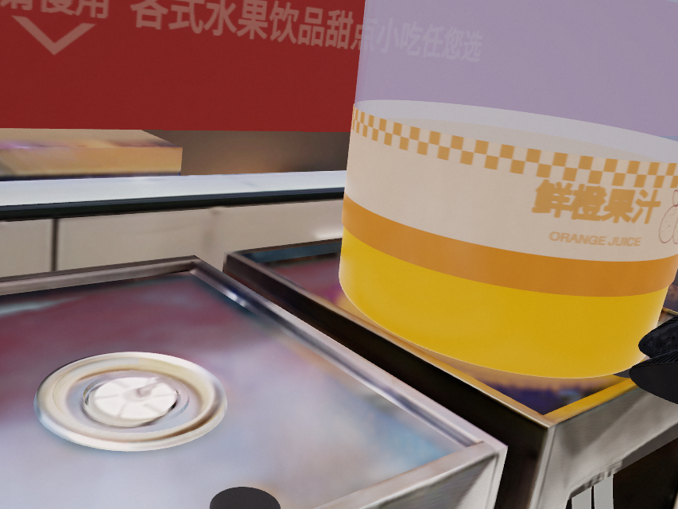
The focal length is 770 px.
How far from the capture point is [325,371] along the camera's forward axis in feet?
1.744

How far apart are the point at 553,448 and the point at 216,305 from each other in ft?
0.911

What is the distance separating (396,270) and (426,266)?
0.096ft

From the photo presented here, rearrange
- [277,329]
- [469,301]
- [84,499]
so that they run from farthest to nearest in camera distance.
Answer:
1. [277,329]
2. [469,301]
3. [84,499]

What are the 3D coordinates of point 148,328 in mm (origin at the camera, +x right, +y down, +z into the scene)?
(-139, 53, 559)

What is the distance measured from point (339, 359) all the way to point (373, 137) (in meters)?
0.168

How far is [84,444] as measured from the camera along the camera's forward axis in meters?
0.408

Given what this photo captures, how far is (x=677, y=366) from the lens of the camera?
34.9 cm

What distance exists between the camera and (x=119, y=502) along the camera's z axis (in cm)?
36.7

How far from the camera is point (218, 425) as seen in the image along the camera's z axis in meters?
0.446

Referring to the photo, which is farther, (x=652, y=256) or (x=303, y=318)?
(x=303, y=318)

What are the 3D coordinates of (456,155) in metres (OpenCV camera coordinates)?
(0.080, -0.067, 0.525)

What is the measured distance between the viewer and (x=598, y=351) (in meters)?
0.564

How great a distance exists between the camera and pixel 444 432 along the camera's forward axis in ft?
1.540

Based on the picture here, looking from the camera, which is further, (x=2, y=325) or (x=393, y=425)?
(x=2, y=325)

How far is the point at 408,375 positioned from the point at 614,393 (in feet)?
0.465

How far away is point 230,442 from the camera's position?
43.0 cm

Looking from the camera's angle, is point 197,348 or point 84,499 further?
point 197,348

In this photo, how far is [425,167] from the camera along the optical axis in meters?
0.540

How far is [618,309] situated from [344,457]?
0.807 ft

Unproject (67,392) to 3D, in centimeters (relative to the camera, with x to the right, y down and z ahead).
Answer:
(-16.1, 8.2, 45.5)

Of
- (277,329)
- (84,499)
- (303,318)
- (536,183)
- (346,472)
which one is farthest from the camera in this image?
(303,318)

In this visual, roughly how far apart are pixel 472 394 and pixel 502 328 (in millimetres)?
58
